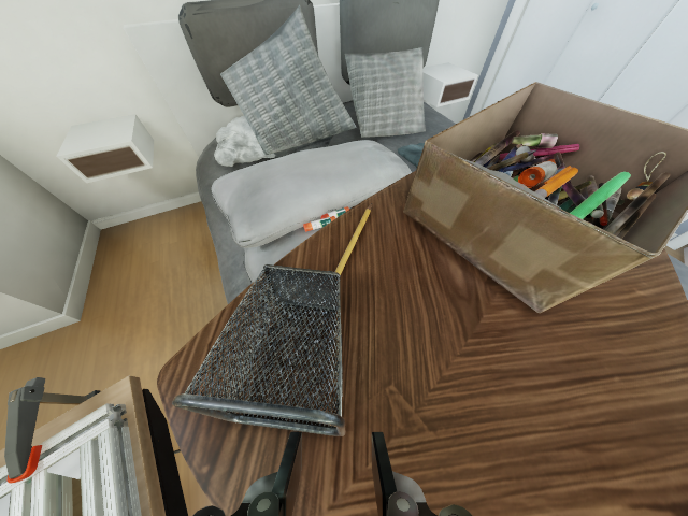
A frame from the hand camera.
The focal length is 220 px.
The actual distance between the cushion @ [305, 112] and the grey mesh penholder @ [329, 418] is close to 122.6 centimeters.
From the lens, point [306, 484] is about 17.0 centimeters away.
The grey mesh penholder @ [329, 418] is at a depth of 11.5 centimeters.
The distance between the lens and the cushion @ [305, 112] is 105.4 centimeters.
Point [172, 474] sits 36.9 centimeters from the camera.
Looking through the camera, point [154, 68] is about 114.0 centimeters away.
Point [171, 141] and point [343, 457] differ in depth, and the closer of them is point [343, 457].
